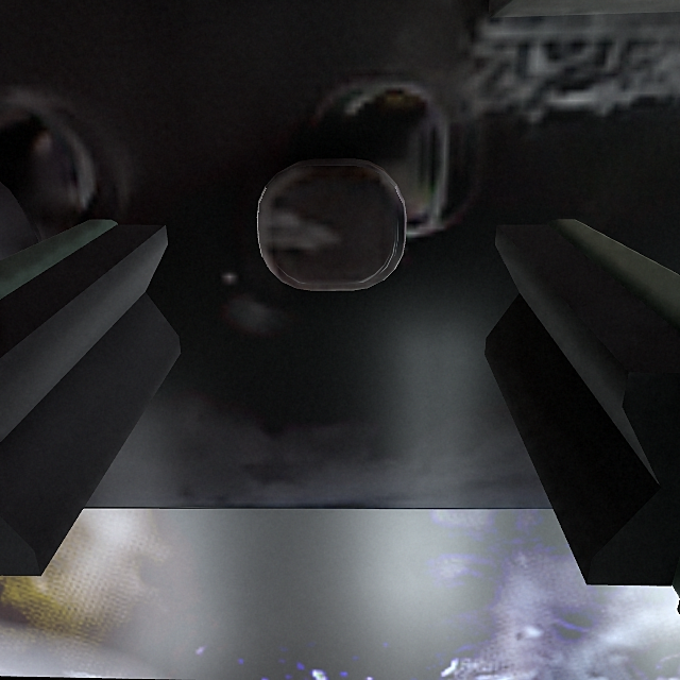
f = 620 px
With the spot at pixel [129, 116] set to zero depth, the spot at pixel [196, 464] sits at 3.3 centimetres.
The distance from the camera to the spot at pixel [507, 87] comes out to 16.1 centimetres.
Seen from the camera, the spot at pixel [333, 120] lies at a depth of 16.5 centimetres.
The spot at pixel [544, 122] appears at a camera distance of 16.4 centimetres.
The vector from the spot at pixel [194, 73] to the spot at pixel [129, 116] has a length of 2.1 centimetres.
Measured point to point, the spot at pixel [544, 122] and the spot at pixel [333, 120] are 5.5 centimetres apart.
The camera is separated from the spot at pixel [418, 191] by 17.0 centimetres.
